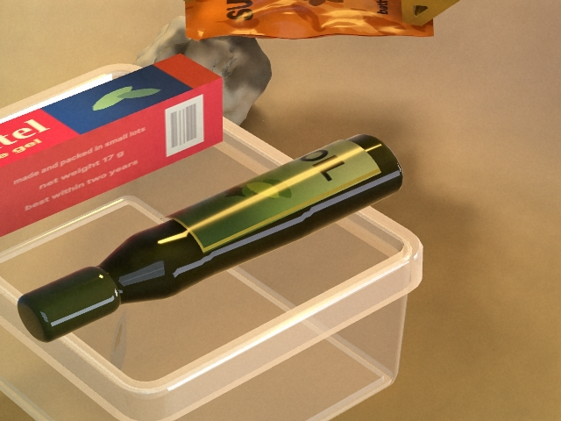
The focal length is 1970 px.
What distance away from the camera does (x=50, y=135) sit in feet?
1.788

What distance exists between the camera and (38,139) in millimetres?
543

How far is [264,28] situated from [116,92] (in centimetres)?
7.9

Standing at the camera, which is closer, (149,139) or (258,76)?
(149,139)

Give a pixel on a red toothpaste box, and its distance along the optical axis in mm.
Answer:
(181,107), 568 mm

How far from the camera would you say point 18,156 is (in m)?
0.536

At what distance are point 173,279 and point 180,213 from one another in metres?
0.022

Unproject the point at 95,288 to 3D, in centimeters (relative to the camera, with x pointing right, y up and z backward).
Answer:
(-4.7, -2.0, -49.9)

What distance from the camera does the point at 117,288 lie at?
19.76 inches

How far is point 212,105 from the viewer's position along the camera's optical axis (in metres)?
0.576

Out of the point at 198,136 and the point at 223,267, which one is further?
the point at 198,136

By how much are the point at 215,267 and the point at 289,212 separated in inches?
1.02

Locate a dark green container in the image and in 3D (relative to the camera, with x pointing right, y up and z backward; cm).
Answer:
[295, 196], at (0.4, 0.4, -52.6)

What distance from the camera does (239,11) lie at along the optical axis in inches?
24.97

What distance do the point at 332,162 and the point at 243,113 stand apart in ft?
0.433

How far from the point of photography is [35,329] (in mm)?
496

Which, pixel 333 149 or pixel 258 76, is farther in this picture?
pixel 258 76

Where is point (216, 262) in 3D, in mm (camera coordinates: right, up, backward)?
(-17, -14, -513)

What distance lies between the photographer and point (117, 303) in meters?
0.502
